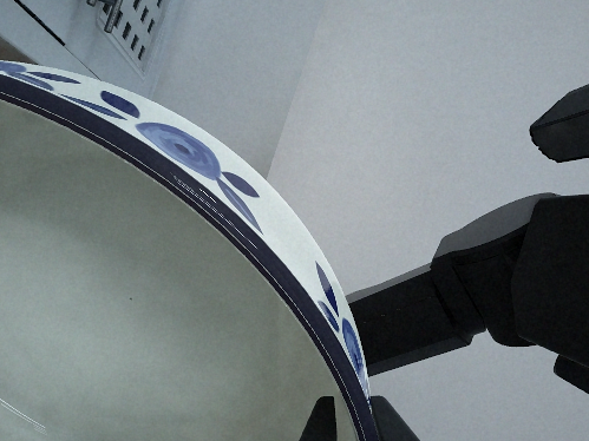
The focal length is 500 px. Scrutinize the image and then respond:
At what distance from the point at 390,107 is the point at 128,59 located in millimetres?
659

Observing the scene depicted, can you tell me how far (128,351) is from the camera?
0.16 metres

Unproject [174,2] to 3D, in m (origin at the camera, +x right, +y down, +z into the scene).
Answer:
(-0.227, -0.411, 0.946)

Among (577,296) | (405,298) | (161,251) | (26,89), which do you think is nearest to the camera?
(26,89)

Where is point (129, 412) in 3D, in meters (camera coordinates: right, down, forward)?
(-0.056, 0.065, 0.170)

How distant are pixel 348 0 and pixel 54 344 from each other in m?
1.23

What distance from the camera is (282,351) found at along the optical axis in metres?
0.15

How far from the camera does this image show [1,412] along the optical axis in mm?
165

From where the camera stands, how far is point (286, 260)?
0.07 meters

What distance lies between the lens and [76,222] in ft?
0.48

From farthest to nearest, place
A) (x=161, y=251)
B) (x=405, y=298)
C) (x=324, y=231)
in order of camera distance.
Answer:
(x=324, y=231) > (x=405, y=298) > (x=161, y=251)

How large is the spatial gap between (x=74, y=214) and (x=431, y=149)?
1186 mm

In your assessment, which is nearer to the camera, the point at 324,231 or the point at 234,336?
the point at 234,336

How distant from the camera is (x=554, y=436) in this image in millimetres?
1277

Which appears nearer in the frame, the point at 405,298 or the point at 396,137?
the point at 405,298

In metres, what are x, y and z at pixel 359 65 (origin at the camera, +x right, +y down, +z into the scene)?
(0.160, -0.381, 1.230)

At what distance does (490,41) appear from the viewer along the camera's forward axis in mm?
1258

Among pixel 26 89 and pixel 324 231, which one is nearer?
pixel 26 89

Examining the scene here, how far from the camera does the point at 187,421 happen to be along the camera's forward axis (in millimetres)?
167

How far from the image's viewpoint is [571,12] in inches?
50.21

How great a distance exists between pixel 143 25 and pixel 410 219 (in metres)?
0.75

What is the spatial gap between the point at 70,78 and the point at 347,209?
1158mm

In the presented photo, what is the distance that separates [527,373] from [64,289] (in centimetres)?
134.3
